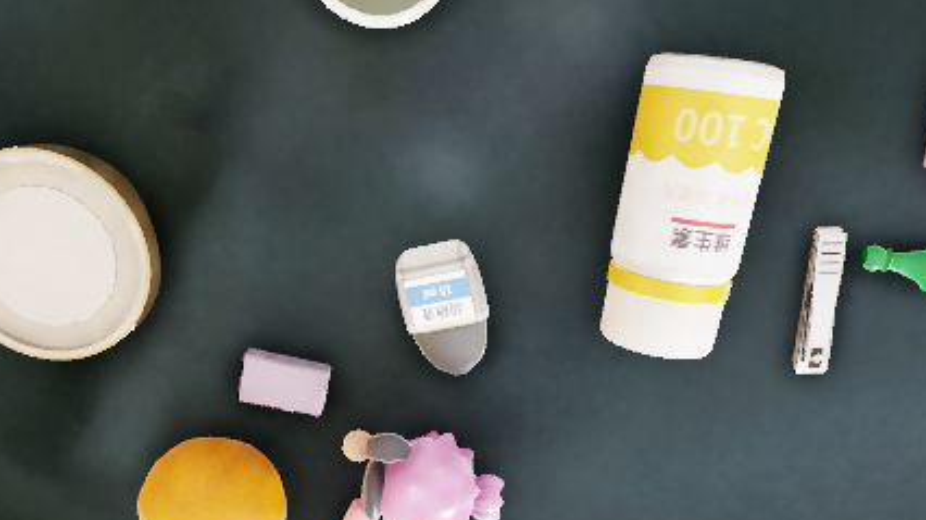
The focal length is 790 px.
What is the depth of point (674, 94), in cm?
23.5
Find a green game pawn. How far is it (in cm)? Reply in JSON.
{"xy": [918, 268], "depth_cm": 27.7}
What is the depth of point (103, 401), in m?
0.31
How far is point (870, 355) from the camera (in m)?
0.30
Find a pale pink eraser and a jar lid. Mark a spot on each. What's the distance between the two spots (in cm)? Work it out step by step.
Pale pink eraser: at (309, 386), depth ≈ 29.6 cm
Jar lid: at (7, 216), depth ≈ 26.6 cm
Offset in the image plane ≈ 11.2 cm
Depth offset = 29.6 − 26.6 = 3.0 cm
Total distance = √(offset in the image plane² + depth offset²) = √(11.2² + 3.0²) = 11.6 cm
